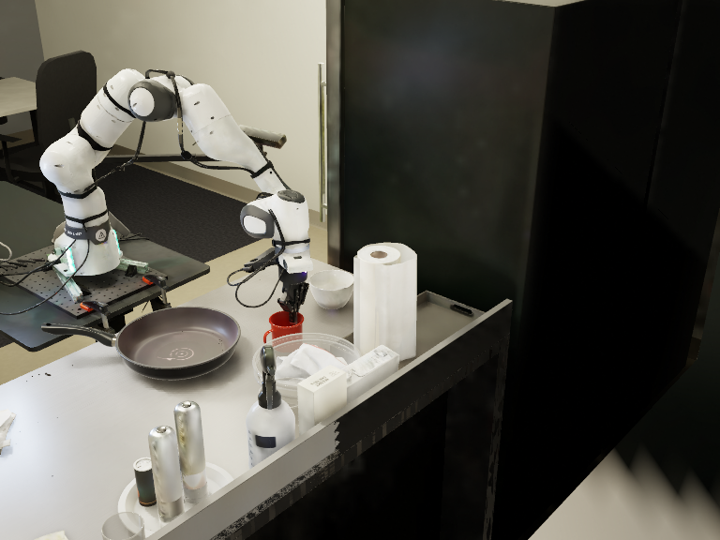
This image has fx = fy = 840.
(1) camera to the white bowl at (327,281) distance pls
Report lengths in metres.
Solution: The white bowl at (327,281) is at a depth of 2.44 m.
(2) farther from camera: the spot at (372,217) or the spot at (32,382)?
Solution: Between the spot at (32,382) and the spot at (372,217), the one that lies farther from the camera is the spot at (372,217).
(3) Camera-to-dark frying pan at (164,343) range? Report lengths in metres.
Solution: The photo places the dark frying pan at (164,343) at a depth of 2.20 m.
(4) depth of the spot at (424,462)
Report lengths in metres.
Solution: Measured from the camera, the spot at (424,462) is 2.42 m away.
(5) Distance from camera to the spot at (349,79): does it exceed 5 m? Answer yes or no.
Solution: no
